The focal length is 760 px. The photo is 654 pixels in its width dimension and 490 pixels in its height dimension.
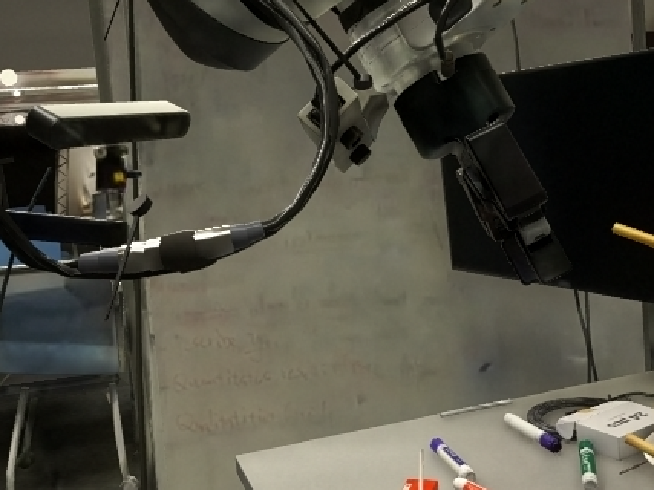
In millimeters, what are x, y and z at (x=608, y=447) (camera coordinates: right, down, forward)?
(366, 263, 988)

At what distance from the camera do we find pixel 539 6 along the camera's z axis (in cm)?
183.0

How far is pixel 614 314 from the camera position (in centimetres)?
197.4

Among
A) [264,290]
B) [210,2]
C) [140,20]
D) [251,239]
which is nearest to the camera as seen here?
[251,239]

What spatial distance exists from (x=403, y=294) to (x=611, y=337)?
1.994 feet

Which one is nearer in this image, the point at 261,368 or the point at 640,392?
the point at 640,392

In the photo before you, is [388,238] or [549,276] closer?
[549,276]

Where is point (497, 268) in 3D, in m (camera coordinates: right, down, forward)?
(0.322, 0.045, 1.437)

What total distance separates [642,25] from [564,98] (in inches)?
34.02

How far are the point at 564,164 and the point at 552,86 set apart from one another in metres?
0.128

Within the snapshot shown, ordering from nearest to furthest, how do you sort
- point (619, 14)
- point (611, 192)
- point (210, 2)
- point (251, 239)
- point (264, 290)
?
1. point (251, 239)
2. point (210, 2)
3. point (611, 192)
4. point (264, 290)
5. point (619, 14)

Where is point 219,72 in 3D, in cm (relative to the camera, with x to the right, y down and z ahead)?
(-22.7, -36.4, 161.1)

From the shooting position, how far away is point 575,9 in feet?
6.106

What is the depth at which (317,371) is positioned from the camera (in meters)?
1.736

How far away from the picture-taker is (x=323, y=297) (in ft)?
5.659

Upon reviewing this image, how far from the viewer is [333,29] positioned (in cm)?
167.8

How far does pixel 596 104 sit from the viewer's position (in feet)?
3.762

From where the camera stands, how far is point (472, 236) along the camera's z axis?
1.486 metres

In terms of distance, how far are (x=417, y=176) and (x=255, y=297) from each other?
46.8 centimetres

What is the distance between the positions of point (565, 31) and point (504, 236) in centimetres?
145.5

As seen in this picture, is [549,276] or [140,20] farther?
[140,20]

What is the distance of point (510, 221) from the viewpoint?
1.575 ft

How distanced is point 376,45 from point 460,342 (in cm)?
139.8
